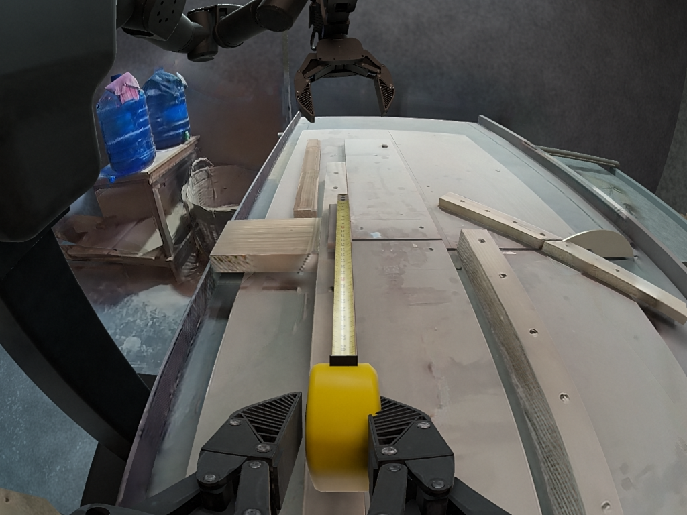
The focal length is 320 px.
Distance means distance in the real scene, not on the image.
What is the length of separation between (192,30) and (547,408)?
0.823m

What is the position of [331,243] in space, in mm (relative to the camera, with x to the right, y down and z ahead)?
(-13, -16, 366)

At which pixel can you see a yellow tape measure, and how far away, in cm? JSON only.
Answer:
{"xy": [340, 430], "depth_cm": 11.6}

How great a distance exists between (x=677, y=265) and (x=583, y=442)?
19.70 inches

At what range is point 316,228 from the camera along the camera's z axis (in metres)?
0.430

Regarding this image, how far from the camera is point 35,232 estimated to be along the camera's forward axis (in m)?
0.217

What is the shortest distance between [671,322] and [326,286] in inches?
21.08

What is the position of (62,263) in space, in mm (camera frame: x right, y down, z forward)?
(-454, 10, 380)

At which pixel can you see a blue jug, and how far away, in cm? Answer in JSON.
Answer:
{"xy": [133, 137], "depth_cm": 120.2}

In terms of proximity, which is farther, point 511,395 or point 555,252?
point 555,252

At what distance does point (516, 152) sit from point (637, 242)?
0.549 metres

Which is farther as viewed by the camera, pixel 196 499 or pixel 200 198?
pixel 200 198

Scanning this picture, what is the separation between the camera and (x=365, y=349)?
279mm

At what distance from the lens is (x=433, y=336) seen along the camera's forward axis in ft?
0.947

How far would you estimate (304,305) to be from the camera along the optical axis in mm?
349

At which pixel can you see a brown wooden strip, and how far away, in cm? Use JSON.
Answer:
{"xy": [312, 164], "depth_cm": 66.0}

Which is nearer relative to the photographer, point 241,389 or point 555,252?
point 241,389

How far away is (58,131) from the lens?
8.61 inches

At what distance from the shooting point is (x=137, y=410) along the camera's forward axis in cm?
54.3

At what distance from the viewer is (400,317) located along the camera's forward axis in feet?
1.016
